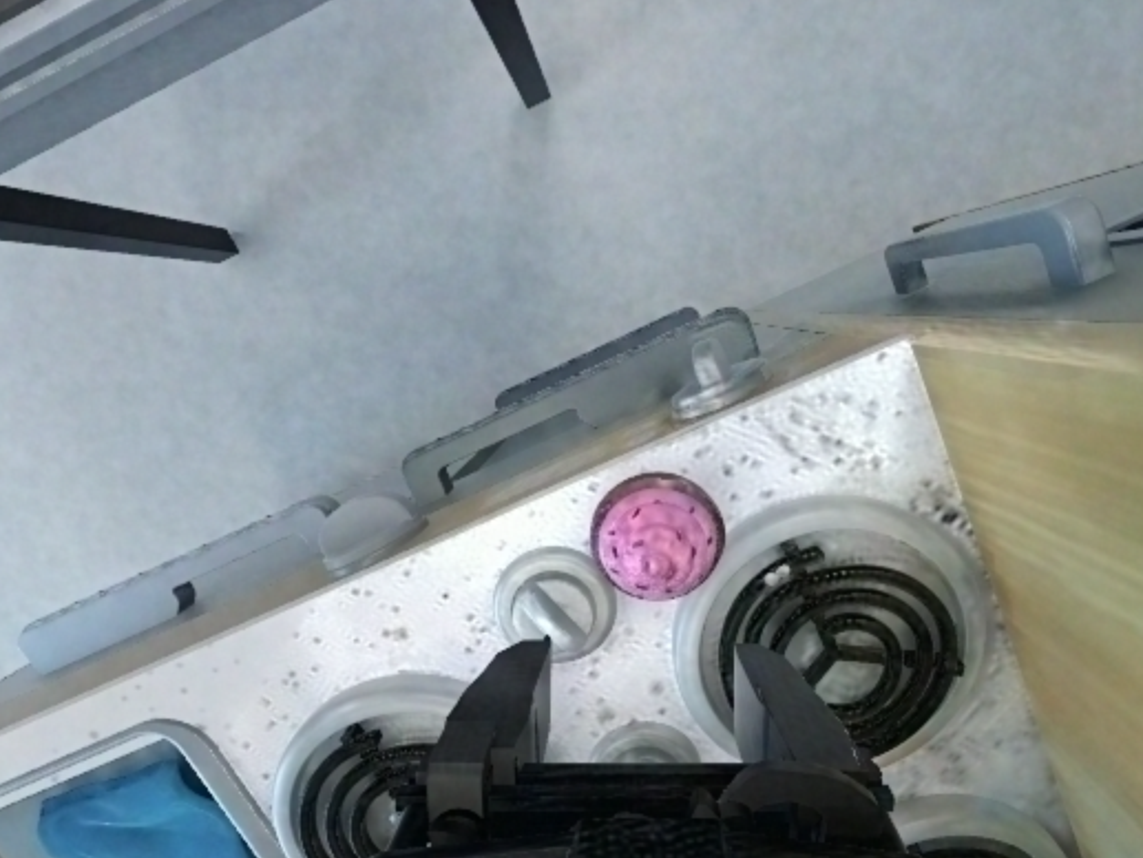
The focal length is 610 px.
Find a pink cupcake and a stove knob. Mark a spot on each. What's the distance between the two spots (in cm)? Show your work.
Pink cupcake: pixel (635, 540), depth ≈ 21.2 cm
Stove knob: pixel (549, 595), depth ≈ 25.6 cm
Difference in the image plane ≈ 4.7 cm
Depth difference = 25.6 − 21.2 = 4.4 cm
Total distance = √(difference in the image plane² + depth difference²) = √(4.7² + 4.4²) = 6.4 cm
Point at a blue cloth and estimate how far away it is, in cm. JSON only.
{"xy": [173, 854], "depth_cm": 37.1}
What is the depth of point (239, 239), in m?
0.807
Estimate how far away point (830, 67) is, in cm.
76.9
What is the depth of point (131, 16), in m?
0.151
